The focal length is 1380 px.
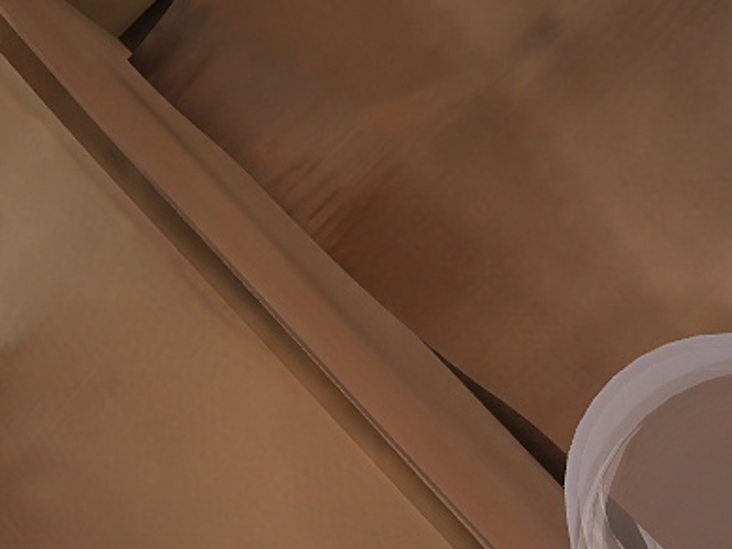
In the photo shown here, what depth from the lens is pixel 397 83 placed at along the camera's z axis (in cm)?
28.5

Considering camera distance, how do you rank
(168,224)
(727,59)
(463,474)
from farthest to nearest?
(727,59) → (463,474) → (168,224)

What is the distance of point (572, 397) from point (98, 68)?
0.115 meters

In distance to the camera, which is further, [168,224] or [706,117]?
[706,117]

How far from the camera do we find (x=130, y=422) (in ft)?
0.694

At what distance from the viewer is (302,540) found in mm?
210

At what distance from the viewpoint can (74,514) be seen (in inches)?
8.42

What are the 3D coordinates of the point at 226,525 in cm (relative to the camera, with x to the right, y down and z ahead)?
(-2.1, 3.9, 21.1)

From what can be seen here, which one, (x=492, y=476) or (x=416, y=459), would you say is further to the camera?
(x=492, y=476)

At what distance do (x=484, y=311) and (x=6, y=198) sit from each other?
0.109m

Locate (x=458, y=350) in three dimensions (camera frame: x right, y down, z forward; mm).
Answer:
(19, 16, 283)

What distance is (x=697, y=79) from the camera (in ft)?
0.898

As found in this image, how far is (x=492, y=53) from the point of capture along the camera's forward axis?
28.1cm

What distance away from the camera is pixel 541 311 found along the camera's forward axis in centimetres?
28.0

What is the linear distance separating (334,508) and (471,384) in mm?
201

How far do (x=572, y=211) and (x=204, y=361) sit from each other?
0.100 m

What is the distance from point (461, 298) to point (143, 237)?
3.64 inches

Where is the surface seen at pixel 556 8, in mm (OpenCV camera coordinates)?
(38, -54, 278)

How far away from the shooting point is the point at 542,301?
0.917 ft

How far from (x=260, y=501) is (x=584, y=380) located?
0.091 m

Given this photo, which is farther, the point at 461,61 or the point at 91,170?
the point at 461,61

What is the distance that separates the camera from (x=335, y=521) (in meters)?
0.209

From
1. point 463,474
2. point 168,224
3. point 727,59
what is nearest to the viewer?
point 168,224
